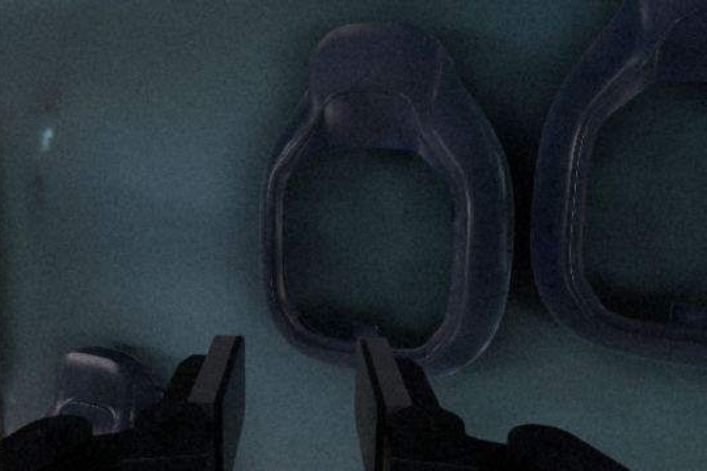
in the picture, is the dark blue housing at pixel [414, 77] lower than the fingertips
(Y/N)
N.
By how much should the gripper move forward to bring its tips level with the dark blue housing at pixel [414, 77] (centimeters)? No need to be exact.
7 centimeters from the fingertips.
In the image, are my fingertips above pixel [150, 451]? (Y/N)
Y.
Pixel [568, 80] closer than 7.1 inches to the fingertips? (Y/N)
Y
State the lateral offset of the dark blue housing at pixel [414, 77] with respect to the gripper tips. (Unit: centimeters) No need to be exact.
Roughly 3 centimeters right.
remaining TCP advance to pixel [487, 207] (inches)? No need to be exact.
Pixel [487, 207] is 2 inches ahead.
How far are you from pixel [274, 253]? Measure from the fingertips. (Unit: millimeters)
Close to 82 millimeters.
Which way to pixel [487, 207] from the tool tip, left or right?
Right!
